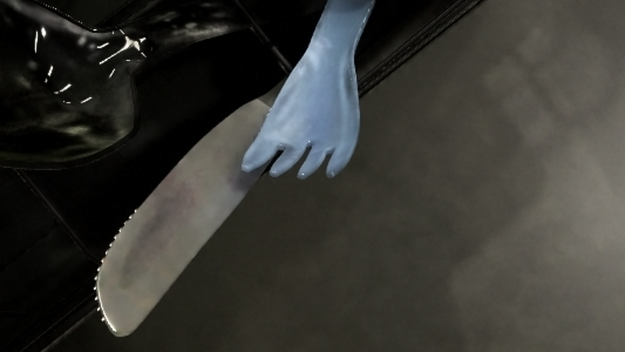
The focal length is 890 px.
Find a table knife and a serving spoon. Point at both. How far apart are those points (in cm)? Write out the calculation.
Table knife: pixel (210, 202), depth ≈ 21.5 cm
Serving spoon: pixel (2, 112), depth ≈ 22.1 cm
Difference across the image ≈ 5.7 cm
Depth difference = 22.1 − 21.5 = 0.6 cm
Distance = √(difference across the image² + depth difference²) = √(5.7² + 0.6²) = 5.7 cm
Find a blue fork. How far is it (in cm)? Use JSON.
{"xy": [318, 86], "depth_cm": 25.8}
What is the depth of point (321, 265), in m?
0.40
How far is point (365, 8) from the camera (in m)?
0.30
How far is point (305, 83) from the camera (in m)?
0.26
